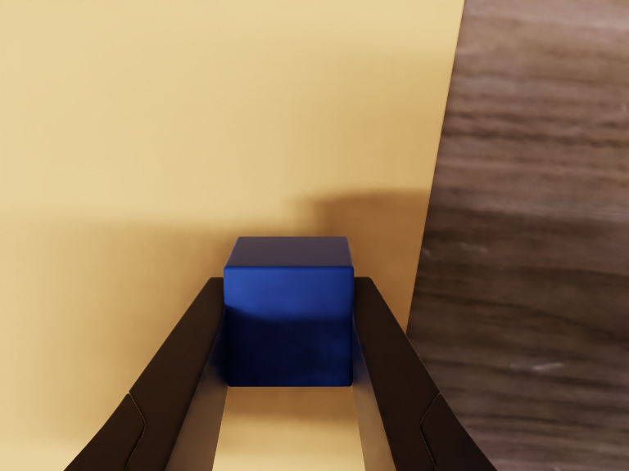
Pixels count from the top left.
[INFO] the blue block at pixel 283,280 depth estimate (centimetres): 12.9
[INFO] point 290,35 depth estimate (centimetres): 16.8
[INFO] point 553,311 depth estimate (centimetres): 18.9
